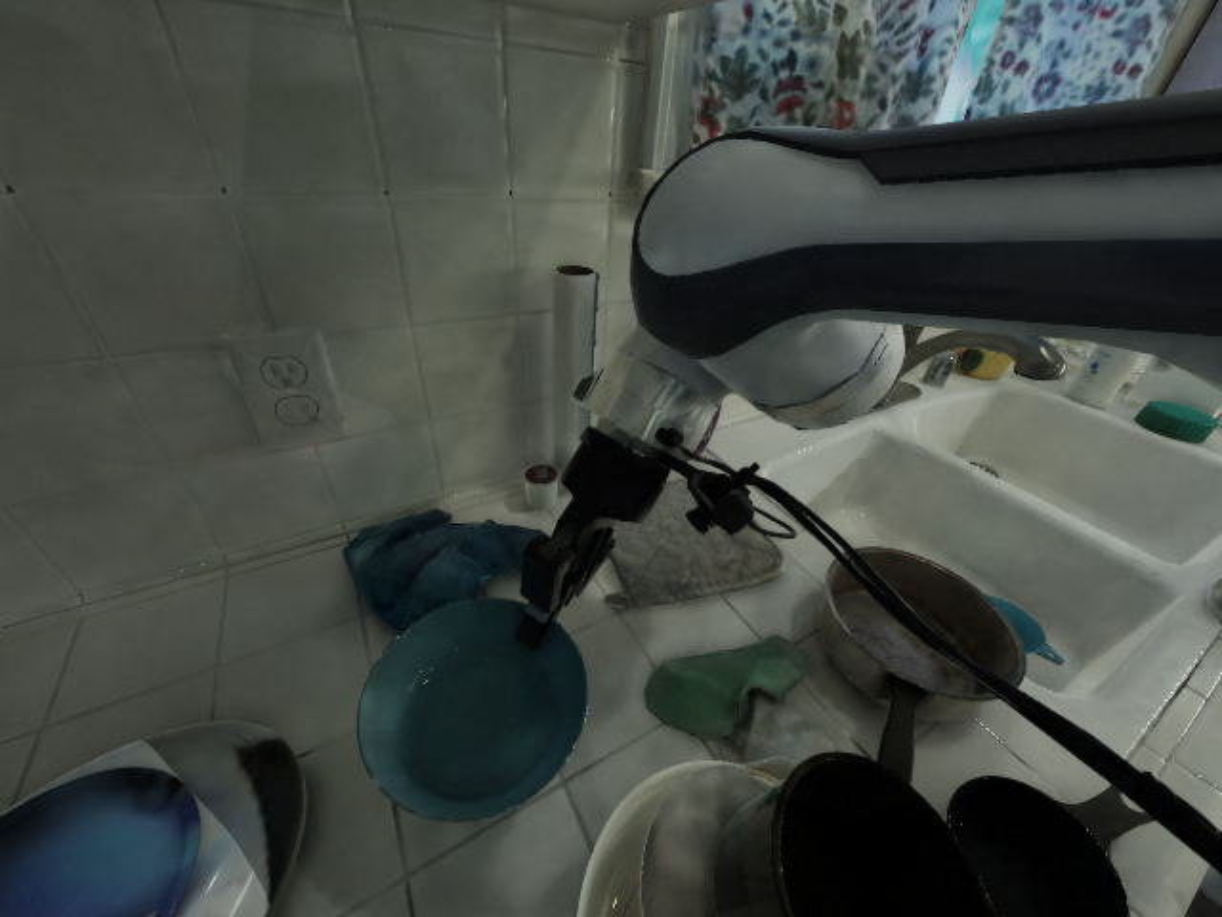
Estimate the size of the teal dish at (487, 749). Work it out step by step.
Physical span ≈ 14.3 cm
Edges: (399, 636), (547, 785)
Span in pixels = √((547 - 399)² + (785 - 636)²) = 210 px
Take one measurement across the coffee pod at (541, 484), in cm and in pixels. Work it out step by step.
Physical span ≈ 6.0 cm
Edges: (541, 462), (541, 510)
Span in pixels = 510 - 462 = 48 px
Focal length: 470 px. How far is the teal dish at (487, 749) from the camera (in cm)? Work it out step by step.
Depth = focal length × physical span / span in pixels = 470 × 14.3 / 210 = 32.0 cm
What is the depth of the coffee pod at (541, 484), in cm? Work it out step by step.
Depth = focal length × physical span / span in pixels = 470 × 6.0 / 48 = 58.8 cm
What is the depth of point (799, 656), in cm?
43.0
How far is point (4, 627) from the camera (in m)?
0.424
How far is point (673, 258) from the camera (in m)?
0.192
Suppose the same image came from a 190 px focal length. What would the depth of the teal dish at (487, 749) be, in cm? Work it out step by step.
Depth = focal length × physical span / span in pixels = 190 × 14.3 / 210 = 12.9 cm
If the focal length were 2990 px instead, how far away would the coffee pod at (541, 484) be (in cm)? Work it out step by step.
Depth = focal length × physical span / span in pixels = 2990 × 6.0 / 48 = 373.8 cm
